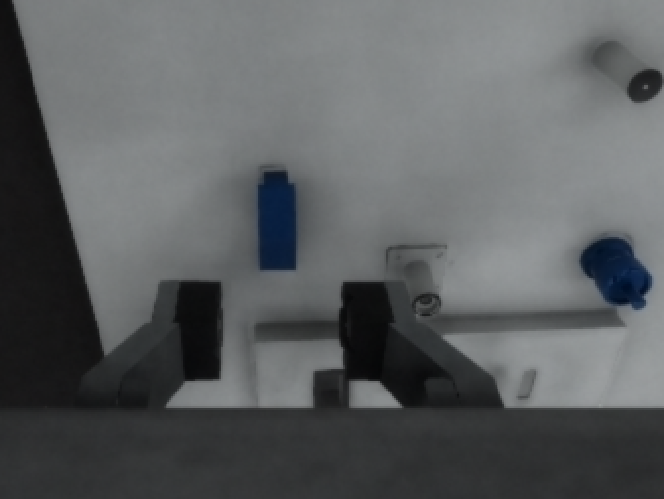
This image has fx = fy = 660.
Taking the blue tapered block at <276, 190> as the reference, how far behind it is the blue stepped cylinder at <605, 255> in depth? [centimetres] Answer: 3.3 cm.
Taking the spot at <412, 401> as the reference, how far behind it is the spot at <97, 247> in depth? [centimetres] Answer: 4.2 cm.
In this picture, how far from the camera is the spot at <190, 243>? [centimetres] Answer: 19.0 cm.
Looking at this photo, what's the depth of the spot at <42, 292>? [centimetres] Answer: 20.6 cm.
what depth is the spot at <651, 190> at
[centimetres] Answer: 19.6 cm.
